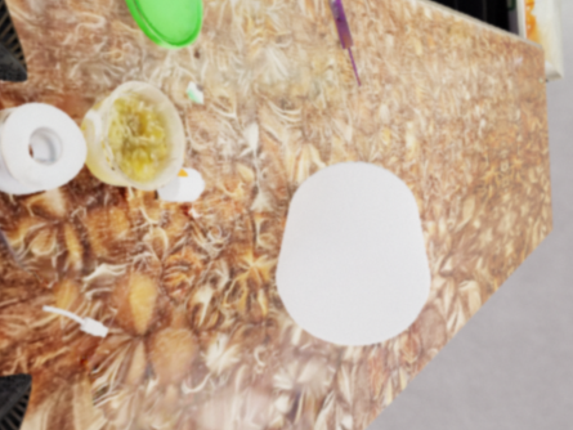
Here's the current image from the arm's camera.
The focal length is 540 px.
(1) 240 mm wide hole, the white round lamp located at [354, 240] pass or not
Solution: Yes.
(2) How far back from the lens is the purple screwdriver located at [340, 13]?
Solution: 616 mm.
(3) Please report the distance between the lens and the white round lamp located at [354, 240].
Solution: 406 mm.
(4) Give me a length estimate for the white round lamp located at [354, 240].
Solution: 164 mm.
